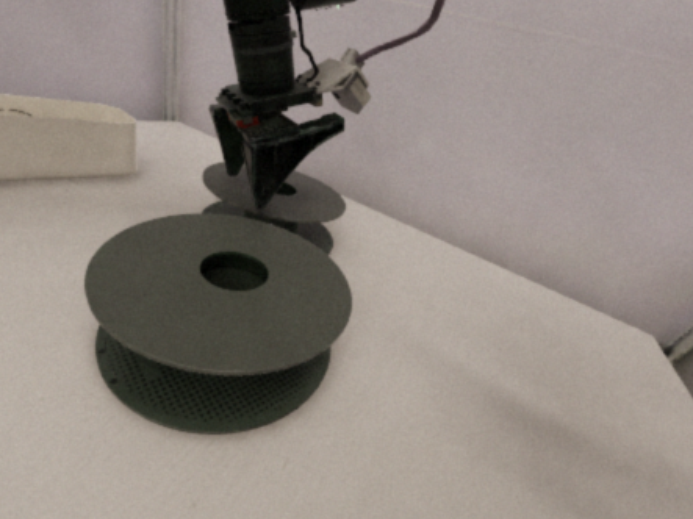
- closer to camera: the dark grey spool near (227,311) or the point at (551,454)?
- the dark grey spool near (227,311)
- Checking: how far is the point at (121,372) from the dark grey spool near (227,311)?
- approx. 9 cm
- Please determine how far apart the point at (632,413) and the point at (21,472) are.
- approx. 54 cm
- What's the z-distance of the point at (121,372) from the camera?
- approx. 21 cm
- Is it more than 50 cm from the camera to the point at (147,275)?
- no
